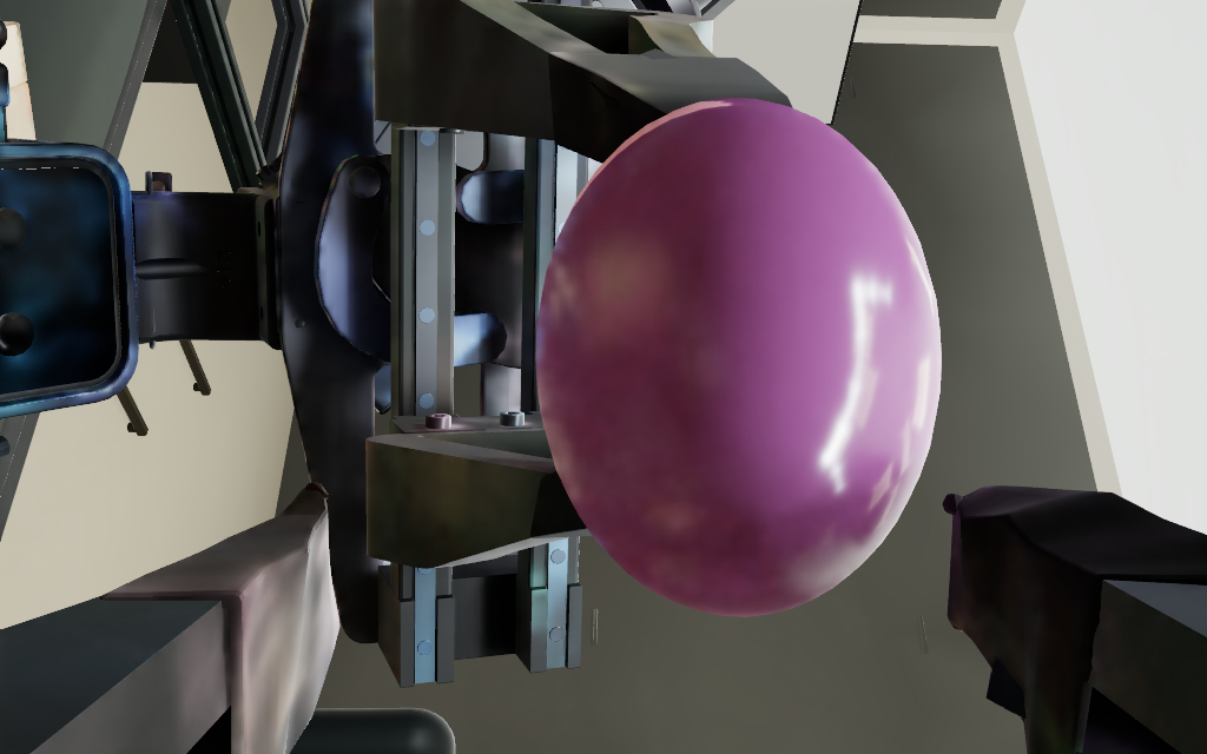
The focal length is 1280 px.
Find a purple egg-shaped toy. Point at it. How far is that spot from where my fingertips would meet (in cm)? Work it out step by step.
Where the fingertips would meet: pixel (641, 531), depth ≈ 12.0 cm
Purple egg-shaped toy: pixel (749, 229), depth ≈ 11.1 cm
Ahead = object depth - fingertip depth = 11.1 - 12.0 = -0.9 cm
Right of the fingertips ≈ 0.9 cm
Down from the fingertips ≈ -2.7 cm
Total distance = √(ahead² + right² + down²) = √((-0.9)² + 0.9² + (-2.7)²) = 3.0 cm
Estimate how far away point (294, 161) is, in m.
0.23
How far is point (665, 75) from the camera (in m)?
0.15
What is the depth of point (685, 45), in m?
0.18
